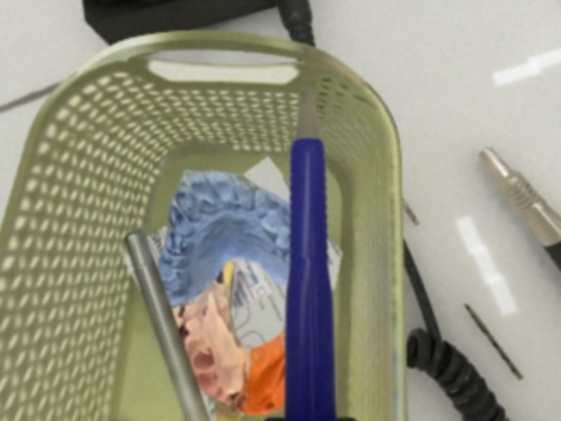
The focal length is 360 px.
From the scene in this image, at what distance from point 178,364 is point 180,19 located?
18.7cm

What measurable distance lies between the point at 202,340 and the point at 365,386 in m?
0.07

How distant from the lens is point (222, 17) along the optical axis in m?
0.21

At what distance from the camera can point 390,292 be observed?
109mm

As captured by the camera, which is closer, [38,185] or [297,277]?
[297,277]

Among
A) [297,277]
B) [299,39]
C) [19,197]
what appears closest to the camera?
[297,277]

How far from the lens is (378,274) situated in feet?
0.42

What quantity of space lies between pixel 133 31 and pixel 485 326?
0.25 m

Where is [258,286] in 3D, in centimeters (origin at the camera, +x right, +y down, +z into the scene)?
(-1.0, 3.7, 19.4)

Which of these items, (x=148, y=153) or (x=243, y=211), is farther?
(x=148, y=153)

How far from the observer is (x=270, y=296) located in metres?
0.19

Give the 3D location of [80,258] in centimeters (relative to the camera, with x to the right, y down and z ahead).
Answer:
(-8.3, 1.9, 15.8)

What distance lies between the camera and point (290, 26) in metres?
0.18

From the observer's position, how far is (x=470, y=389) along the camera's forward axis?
0.17 m

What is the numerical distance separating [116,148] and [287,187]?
8.8 centimetres

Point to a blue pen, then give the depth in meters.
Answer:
[309,338], 0.082 meters

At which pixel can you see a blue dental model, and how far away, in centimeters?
[199, 230], 16.8 centimeters

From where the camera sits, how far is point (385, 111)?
11.5cm

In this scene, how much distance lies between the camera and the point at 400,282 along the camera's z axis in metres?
0.11
